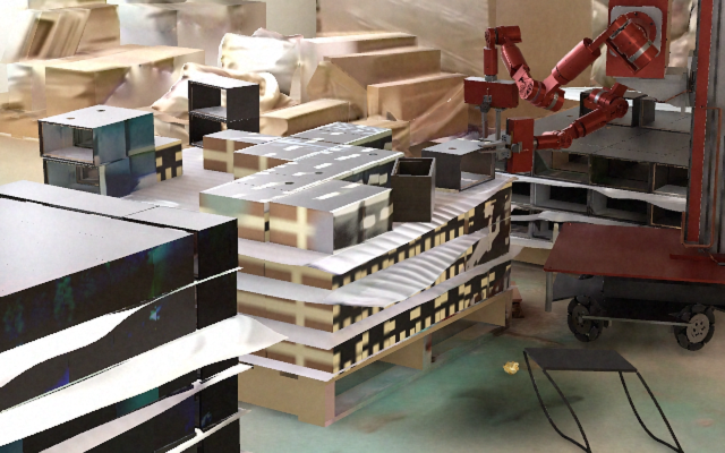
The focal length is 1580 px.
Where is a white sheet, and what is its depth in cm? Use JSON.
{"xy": [356, 327], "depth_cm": 411.9}
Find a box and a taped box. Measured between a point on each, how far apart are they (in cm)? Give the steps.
Box: pixel (246, 101), depth ≈ 509.9 cm
Taped box: pixel (169, 157), depth ≈ 475.6 cm
Gap in the image plane ≈ 28.6 cm
Depth gap = 509.9 - 475.6 = 34.3 cm
Total distance = √(gap in the image plane² + depth gap²) = √(28.6² + 34.3²) = 44.7 cm
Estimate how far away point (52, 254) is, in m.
3.16
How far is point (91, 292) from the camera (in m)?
3.08
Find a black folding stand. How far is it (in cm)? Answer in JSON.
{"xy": [577, 359], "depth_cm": 399.8}
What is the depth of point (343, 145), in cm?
471.9
